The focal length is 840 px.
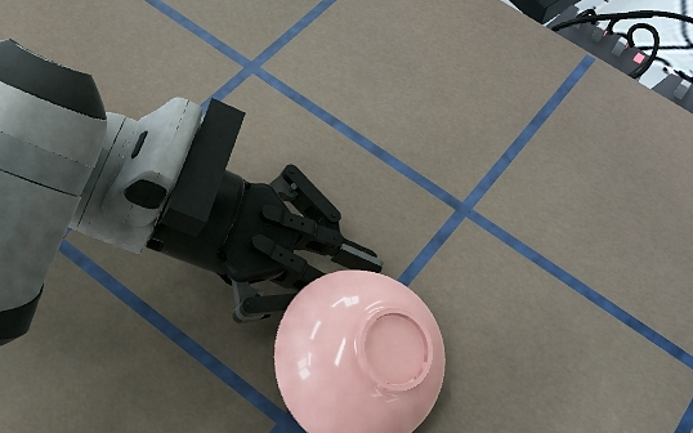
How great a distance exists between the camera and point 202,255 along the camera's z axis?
596 millimetres

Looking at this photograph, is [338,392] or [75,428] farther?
[75,428]

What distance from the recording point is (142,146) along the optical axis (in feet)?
1.809

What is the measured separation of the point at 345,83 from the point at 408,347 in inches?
11.98

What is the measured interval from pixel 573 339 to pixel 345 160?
247 mm

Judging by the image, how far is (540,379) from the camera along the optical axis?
0.650m

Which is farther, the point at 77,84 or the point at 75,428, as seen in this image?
the point at 75,428

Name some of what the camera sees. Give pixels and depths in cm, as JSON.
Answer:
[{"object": "pink bowl", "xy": [354, 364], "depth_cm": 55.7}]

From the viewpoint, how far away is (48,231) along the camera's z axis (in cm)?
48.7

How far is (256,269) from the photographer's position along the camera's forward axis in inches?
23.99

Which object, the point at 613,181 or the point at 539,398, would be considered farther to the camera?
the point at 613,181

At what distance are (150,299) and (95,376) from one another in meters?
0.071

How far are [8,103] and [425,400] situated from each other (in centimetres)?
32.8

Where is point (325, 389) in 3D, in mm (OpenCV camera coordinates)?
(-14, 116, 560)

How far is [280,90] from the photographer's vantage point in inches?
30.46

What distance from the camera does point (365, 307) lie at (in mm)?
573

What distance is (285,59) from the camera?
79.4cm

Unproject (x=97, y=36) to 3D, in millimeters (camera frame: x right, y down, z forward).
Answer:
(-233, -168, 789)
